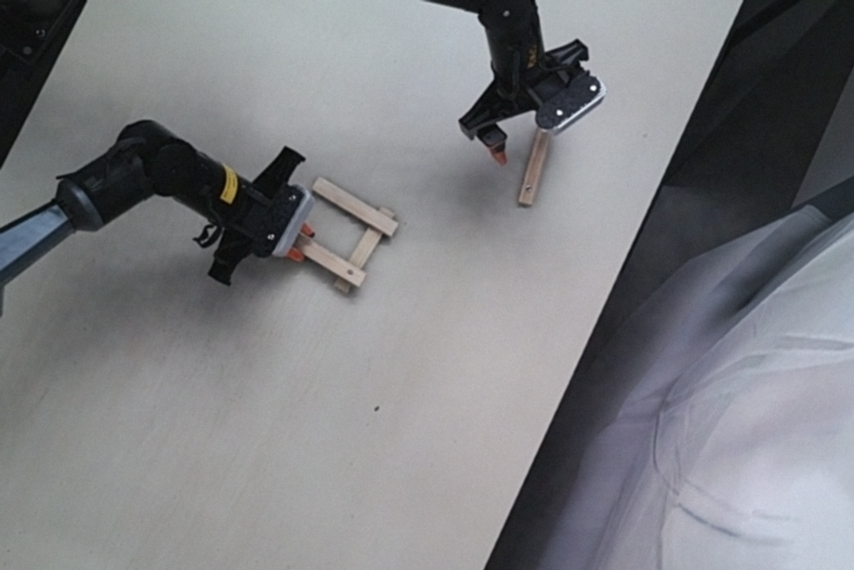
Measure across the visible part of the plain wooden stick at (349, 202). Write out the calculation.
Physical span ≈ 10.9 cm
Endpoints: (315, 182), (394, 230)
Span in pixels = √((394 − 315)² + (230 − 182)²) = 92 px
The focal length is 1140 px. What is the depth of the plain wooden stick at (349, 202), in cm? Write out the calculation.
Distance from the camera = focal length × physical span ÷ span in pixels = 1140 × 10.9 ÷ 92 = 135.1 cm
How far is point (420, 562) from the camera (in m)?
1.35
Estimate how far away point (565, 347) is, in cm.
137.9
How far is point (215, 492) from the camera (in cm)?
131.8
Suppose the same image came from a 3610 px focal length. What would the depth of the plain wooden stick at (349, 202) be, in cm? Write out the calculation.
Distance from the camera = focal length × physical span ÷ span in pixels = 3610 × 10.9 ÷ 92 = 427.7 cm
